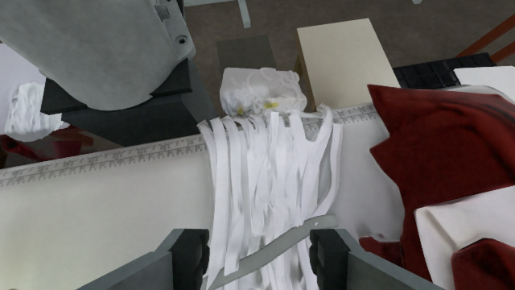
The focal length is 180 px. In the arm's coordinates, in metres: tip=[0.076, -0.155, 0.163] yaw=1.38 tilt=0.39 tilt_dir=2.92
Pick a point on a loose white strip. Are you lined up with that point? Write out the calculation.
Loose white strip: pixel (274, 122)
Spot straight below the gripper: (257, 221)
Error right in the picture ≈ 0.019 m
Error up in the picture ≈ 0.096 m
Picture right, in the arm's axes = (cos(yaw), sin(yaw)) = (cos(1.38), sin(1.38)) = (0.190, 0.982)
Picture up, in the arm's axes = (-sin(yaw), cos(yaw)) = (-0.982, 0.190)
Move = error right × picture right + error up × picture up = 0.019 × (0.190, 0.982) + 0.096 × (-0.982, 0.190) = (-0.091, 0.037) m
Target = tip + move = (0.076, -0.155) + (-0.091, 0.037) = (-0.015, -0.118) m
Length of the move = √((-0.091)² + 0.037²) = 0.098 m
Lined up (within 0.02 m)? 0.098 ≥ 0.02, so no
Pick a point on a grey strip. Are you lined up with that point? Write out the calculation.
Grey strip: pixel (328, 219)
Spot straight below the gripper: (257, 221)
Error right in the picture ≈ 0.068 m
Error up in the picture ≈ 0.001 m
Picture right, in the arm's axes = (cos(yaw), sin(yaw)) = (cos(1.38), sin(1.38)) = (0.190, 0.982)
Picture up, in the arm's axes = (-sin(yaw), cos(yaw)) = (-0.982, 0.190)
Move = error right × picture right + error up × picture up = 0.068 × (0.190, 0.982) + 0.001 × (-0.982, 0.190) = (0.012, 0.067) m
Target = tip + move = (0.076, -0.155) + (0.012, 0.067) = (0.088, -0.088) m
Length of the move = √(0.012² + 0.067²) = 0.068 m
Lined up (within 0.02 m)? 0.068 ≥ 0.02, so no
